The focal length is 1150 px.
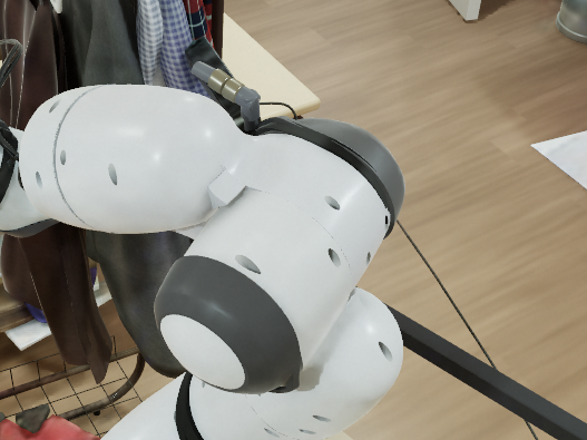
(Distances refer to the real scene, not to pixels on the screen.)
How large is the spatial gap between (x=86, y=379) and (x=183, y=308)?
6.266ft

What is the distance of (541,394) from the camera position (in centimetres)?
262.6

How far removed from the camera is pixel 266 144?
808 mm

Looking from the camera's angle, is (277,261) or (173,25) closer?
(277,261)

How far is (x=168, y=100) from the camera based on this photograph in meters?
0.777

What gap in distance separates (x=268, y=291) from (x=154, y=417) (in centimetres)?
31.0

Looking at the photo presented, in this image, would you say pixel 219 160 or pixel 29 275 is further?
pixel 29 275

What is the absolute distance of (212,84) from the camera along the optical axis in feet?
2.716

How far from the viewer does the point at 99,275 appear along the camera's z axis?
8.615 feet

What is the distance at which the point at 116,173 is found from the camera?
776mm

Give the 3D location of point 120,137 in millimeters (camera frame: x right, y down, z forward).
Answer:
(-117, -56, 774)

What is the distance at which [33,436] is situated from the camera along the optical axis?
87.07 inches

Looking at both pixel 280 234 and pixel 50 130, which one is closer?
pixel 280 234

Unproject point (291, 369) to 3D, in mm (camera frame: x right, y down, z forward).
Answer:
(-2, 99, 763)

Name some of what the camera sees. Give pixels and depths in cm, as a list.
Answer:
- maroon garment (9,17): 168.2 cm

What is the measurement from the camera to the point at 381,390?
32.83 inches

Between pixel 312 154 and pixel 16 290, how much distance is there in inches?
51.63

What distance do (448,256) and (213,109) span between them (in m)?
2.225
